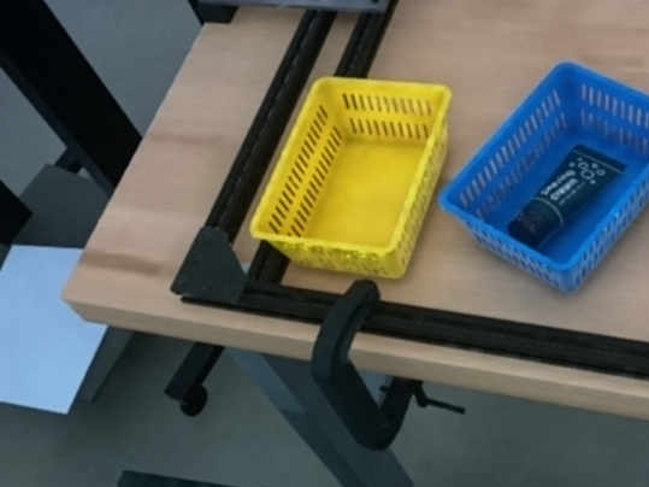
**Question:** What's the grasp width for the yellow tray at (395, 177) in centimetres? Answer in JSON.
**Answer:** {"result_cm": 11.5}

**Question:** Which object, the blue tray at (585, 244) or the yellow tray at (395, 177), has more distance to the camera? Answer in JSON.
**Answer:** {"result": "yellow tray"}

